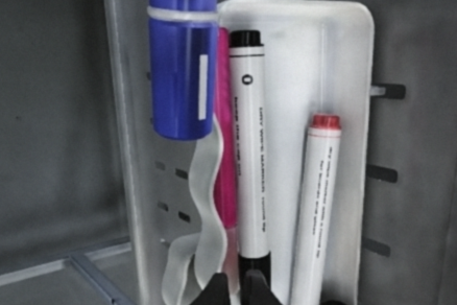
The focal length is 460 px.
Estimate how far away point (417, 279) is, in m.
0.23
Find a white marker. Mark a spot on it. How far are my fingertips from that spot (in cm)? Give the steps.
Where the fingertips would meet: pixel (236, 297), depth: about 18.5 cm
White marker: pixel (247, 85), depth: about 20.1 cm
Ahead = object depth - fingertip depth = 20.1 - 18.5 = 1.6 cm
Right of the fingertips: about 0.4 cm
Down from the fingertips: about -8.9 cm
Total distance = sqrt(ahead^2 + right^2 + down^2) = sqrt(1.6^2 + 0.4^2 + (-8.9)^2) = 9.1 cm
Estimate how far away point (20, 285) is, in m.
0.81
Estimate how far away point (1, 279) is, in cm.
69.1
